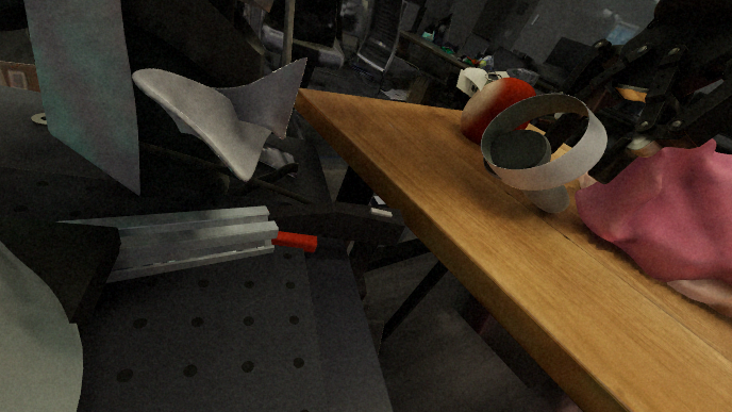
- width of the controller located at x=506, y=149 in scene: 0.090 metres
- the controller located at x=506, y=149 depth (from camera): 0.266 metres
